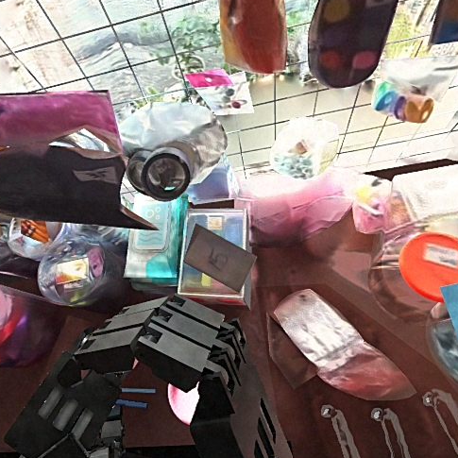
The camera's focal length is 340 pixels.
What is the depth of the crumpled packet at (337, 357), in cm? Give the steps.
Real size ≈ 9.1 cm
Endpoints: (320, 377), (359, 335)
Apparent size = √((359 - 320)² + (377 - 335)²) = 57 px
Depth = focal length × real size / apparent size = 340 × 9.1 / 57 = 54.3 cm
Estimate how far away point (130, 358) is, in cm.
27.6
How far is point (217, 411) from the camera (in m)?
0.259
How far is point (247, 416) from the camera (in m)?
0.282
